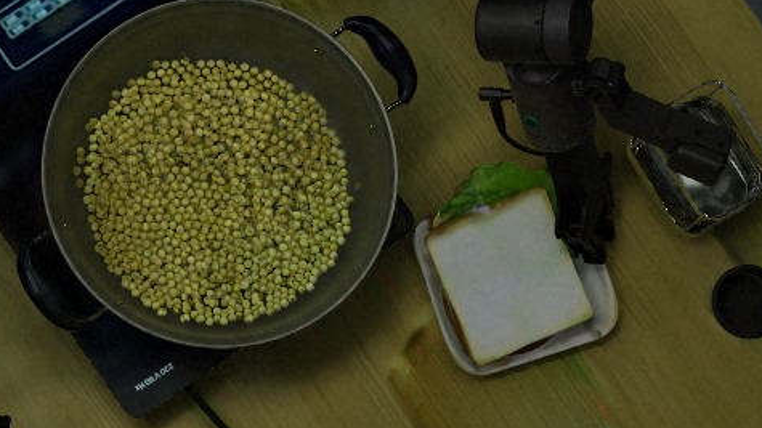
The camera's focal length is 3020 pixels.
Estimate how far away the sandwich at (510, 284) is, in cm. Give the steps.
Actual size ~ 15.6 cm
Edge pixels: (473, 168), (532, 350)
Apparent size = sqrt((532 - 473)**2 + (350 - 168)**2) = 191 px
Depth = focal length * actual size / apparent size = 3020 * 15.6 / 191 = 246.7 cm
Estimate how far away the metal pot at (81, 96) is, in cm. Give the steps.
Actual size ~ 27.8 cm
Edge pixels: (43, 147), (396, 200)
Apparent size = sqrt((396 - 43)**2 + (200 - 147)**2) = 357 px
Depth = focal length * actual size / apparent size = 3020 * 27.8 / 357 = 235.2 cm
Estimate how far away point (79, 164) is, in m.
2.404
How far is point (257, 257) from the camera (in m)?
2.400
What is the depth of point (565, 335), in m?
2.476
